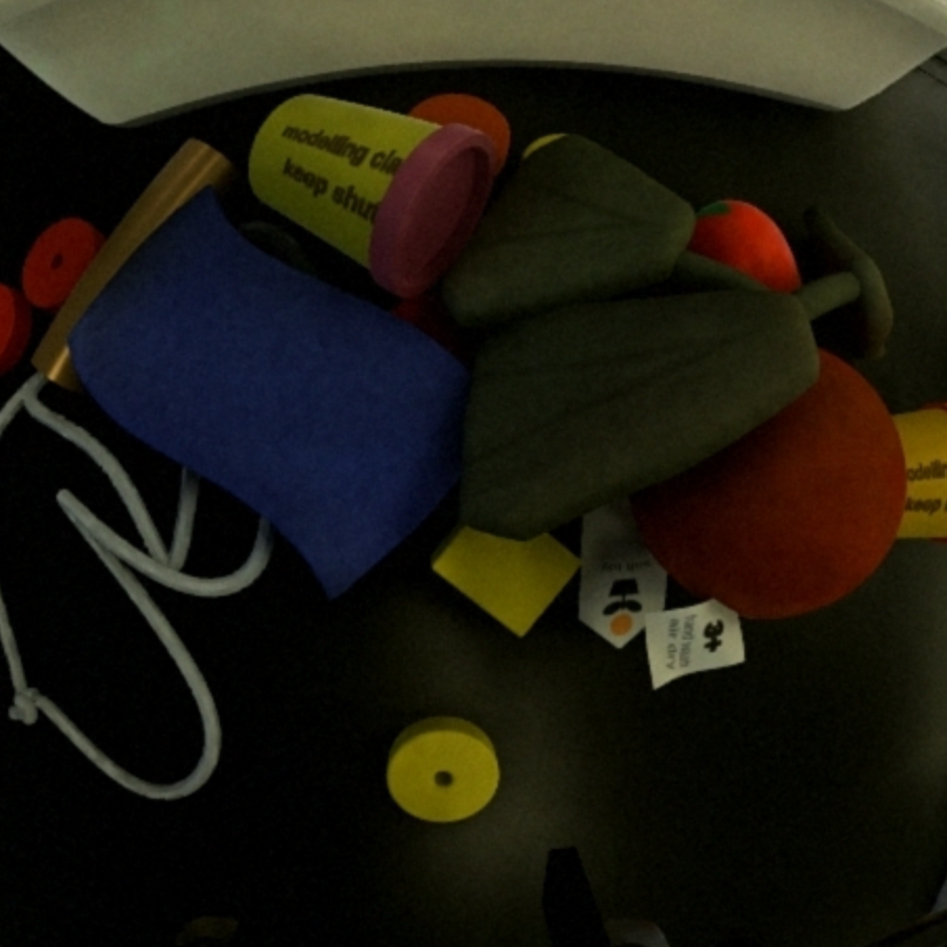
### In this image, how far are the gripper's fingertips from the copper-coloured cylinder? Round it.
20 centimetres

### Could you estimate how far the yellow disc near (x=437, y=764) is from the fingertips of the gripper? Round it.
3 centimetres

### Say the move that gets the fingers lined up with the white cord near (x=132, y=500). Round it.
left: 9 centimetres; up: 9 centimetres

